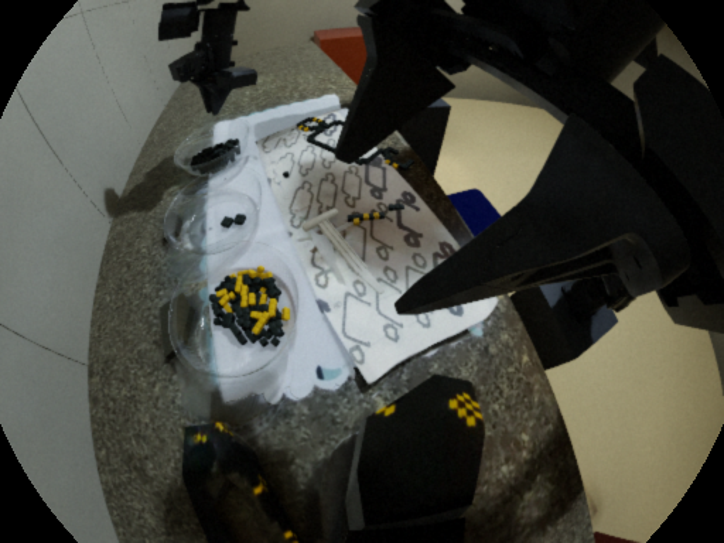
Q1. Which has more distance from the camera: the printed paper sheet seen at column 357, row 323 or point column 365, row 464?
A1. the printed paper sheet seen at column 357, row 323

Q2. What depth does the camera see the clear bowl seen at column 197, row 348 at? A rough figure will do. Spell it out.
A2. twenty-seven centimetres

Q3. Of point column 321, row 403 and point column 422, row 224, which sits deeper in the scene?
A3. point column 422, row 224

Q4. How far does point column 598, row 289 lie from the point of view of this shot? A rough figure will do. Spell it out.
A4. twenty-six centimetres

Q5. Please tell me the depth of point column 361, row 263 as seen from the camera. A rough figure will do. Spell it out.
A5. thirty-three centimetres

Q6. Please estimate how far the clear bowl seen at column 197, row 348 lies from point column 598, row 289. A rough figure will do. Spell it out.
A6. fifty-one centimetres

Q7. What's the depth of point column 115, row 451 in this frame? A rough figure will do. Spell it out.
A7. twenty centimetres

Q8. What depth does the camera see point column 119, row 415 at? A rough figure will do. Spell it out.
A8. twenty-two centimetres

